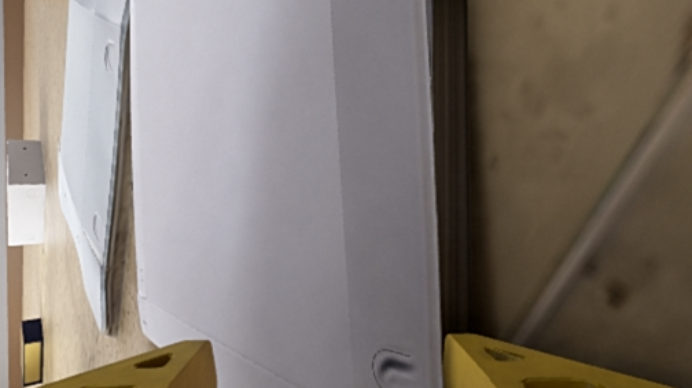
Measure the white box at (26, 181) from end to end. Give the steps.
Real size ~ 27.9 cm
Endpoints: (26, 140), (26, 244)
Size in pixels = 244 - 140 = 104 px
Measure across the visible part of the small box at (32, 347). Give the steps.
Real size ~ 18.4 cm
Endpoints: (32, 319), (32, 384)
Size in pixels = 384 - 319 = 65 px
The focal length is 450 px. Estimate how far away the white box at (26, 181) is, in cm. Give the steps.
Distance = focal length * real size / size in pixels = 450 * 27.9 / 104 = 120.7 cm
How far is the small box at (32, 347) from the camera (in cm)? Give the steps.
Distance = focal length * real size / size in pixels = 450 * 18.4 / 65 = 127.4 cm
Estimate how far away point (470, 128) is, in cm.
10.2
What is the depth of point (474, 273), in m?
0.10
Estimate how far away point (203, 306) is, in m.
0.19
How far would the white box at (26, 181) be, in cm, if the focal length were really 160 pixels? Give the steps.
Distance = focal length * real size / size in pixels = 160 * 27.9 / 104 = 42.9 cm
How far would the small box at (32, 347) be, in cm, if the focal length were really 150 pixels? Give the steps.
Distance = focal length * real size / size in pixels = 150 * 18.4 / 65 = 42.5 cm
